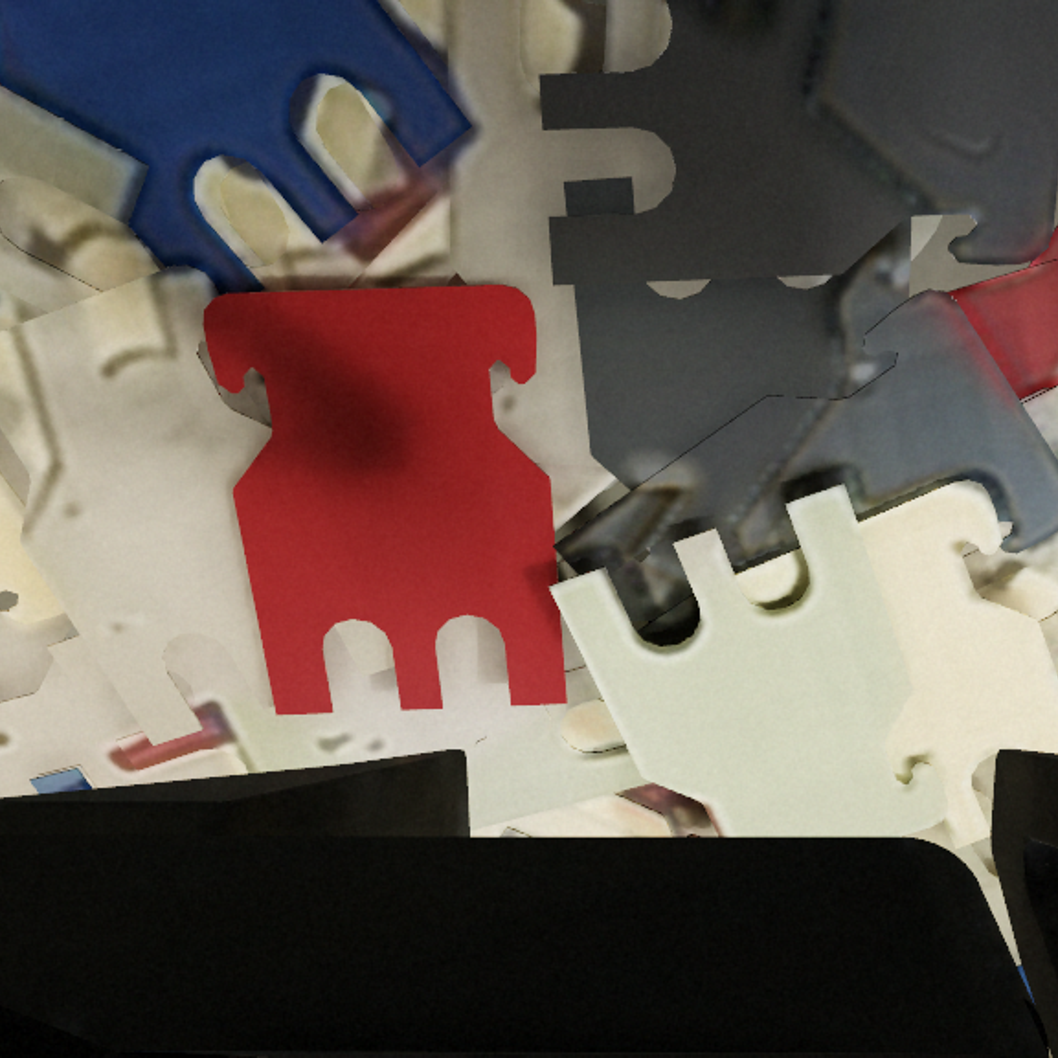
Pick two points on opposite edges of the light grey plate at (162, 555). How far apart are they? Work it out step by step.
Real span ~ 4.2 cm
Opposite edges: (29, 559), (240, 478)
Span in pixels = sqrt((240 - 29)**2 + (559 - 478)**2) = 226 px
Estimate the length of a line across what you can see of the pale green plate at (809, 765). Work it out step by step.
Real span ~ 5.5 cm
Opposite edges: (626, 745), (899, 650)
Span in pixels = sqrt((899 - 626)**2 + (745 - 650)**2) = 289 px
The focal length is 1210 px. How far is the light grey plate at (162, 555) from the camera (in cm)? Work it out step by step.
Depth = focal length * real span / span in pixels = 1210 * 4.2 / 226 = 22.5 cm
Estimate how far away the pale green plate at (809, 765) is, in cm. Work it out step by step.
Depth = focal length * real span / span in pixels = 1210 * 5.5 / 289 = 23.0 cm
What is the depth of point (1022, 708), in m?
0.23
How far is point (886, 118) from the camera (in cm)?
18.5
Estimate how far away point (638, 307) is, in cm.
19.7
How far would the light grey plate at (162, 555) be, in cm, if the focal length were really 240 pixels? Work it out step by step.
Depth = focal length * real span / span in pixels = 240 * 4.2 / 226 = 4.5 cm
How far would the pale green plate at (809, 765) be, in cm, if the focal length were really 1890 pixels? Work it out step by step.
Depth = focal length * real span / span in pixels = 1890 * 5.5 / 289 = 36.0 cm
